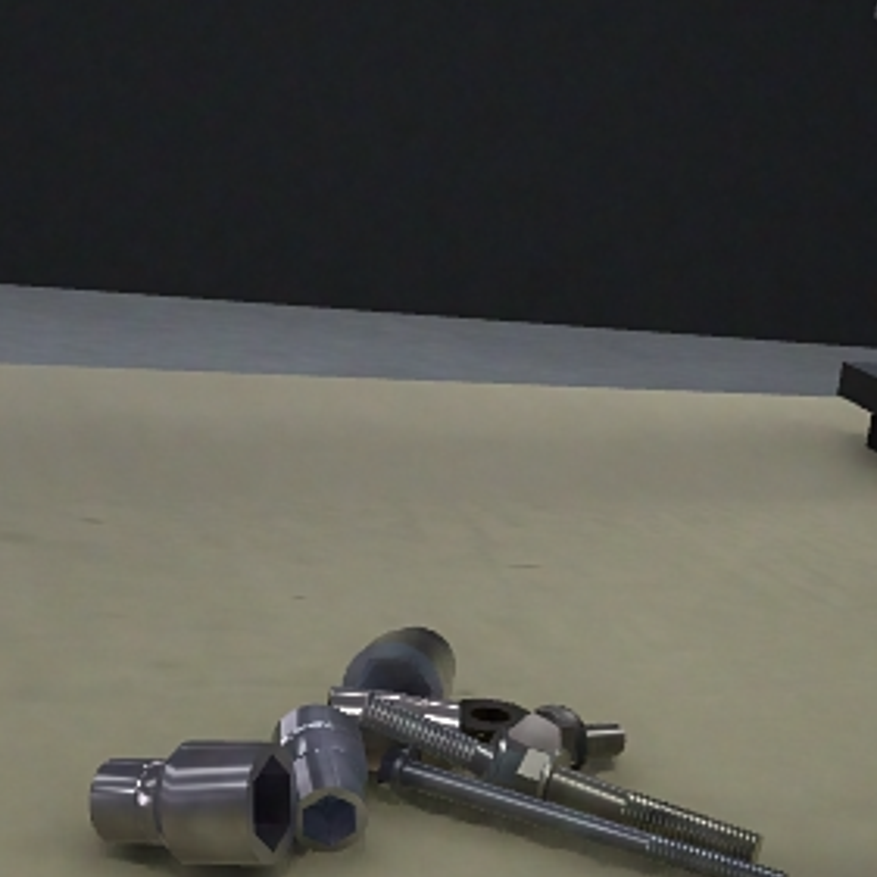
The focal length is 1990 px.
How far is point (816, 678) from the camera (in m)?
0.397
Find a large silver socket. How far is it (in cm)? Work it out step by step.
Position in the image: (241, 781)
Opposite edges: (90, 802), (299, 802)
Span in pixels = 299 - 90 = 209 px
Actual span ≈ 2.8 cm
Depth = focal length × actual span / span in pixels = 1990 × 2.8 / 209 = 26.7 cm
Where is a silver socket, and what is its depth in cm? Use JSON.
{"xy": [301, 731], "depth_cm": 29.6}
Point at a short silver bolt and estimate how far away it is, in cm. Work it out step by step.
Position in the image: (488, 769)
Opposite edges: (362, 711), (521, 764)
Span in pixels = √((521 - 362)² + (764 - 711)²) = 168 px
Actual span ≈ 2.6 cm
Depth = focal length × actual span / span in pixels = 1990 × 2.6 / 168 = 30.8 cm
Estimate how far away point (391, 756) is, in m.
0.308
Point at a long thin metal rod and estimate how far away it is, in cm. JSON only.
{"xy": [401, 763], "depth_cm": 30.6}
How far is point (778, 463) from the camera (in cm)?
57.8
